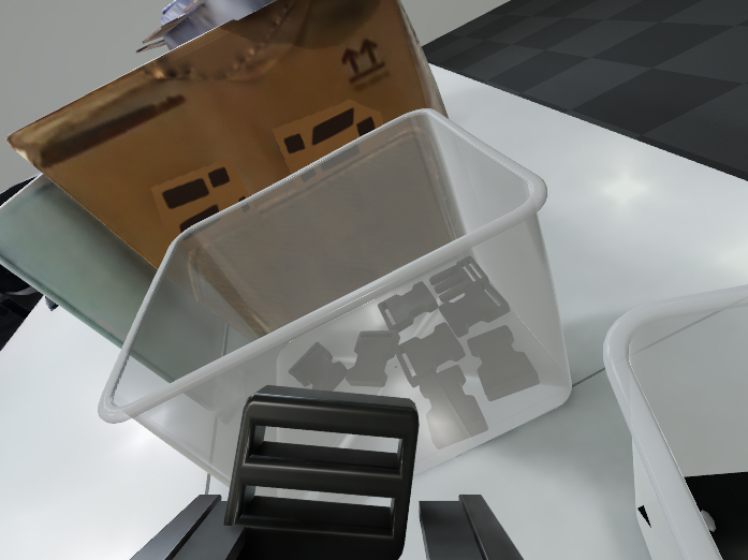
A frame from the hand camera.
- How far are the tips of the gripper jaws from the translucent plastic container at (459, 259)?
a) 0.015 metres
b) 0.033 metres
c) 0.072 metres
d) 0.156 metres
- d
